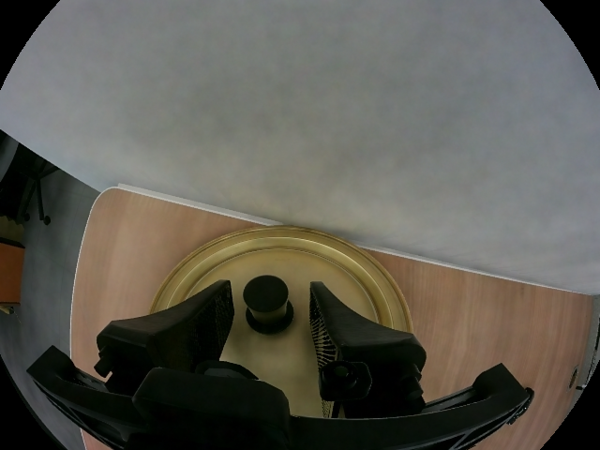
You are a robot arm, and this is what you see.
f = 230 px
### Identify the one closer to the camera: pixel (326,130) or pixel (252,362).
pixel (326,130)

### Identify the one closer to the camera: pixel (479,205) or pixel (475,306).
pixel (479,205)

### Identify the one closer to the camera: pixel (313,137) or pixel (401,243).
pixel (313,137)

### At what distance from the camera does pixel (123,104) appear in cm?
~6.4 centimeters

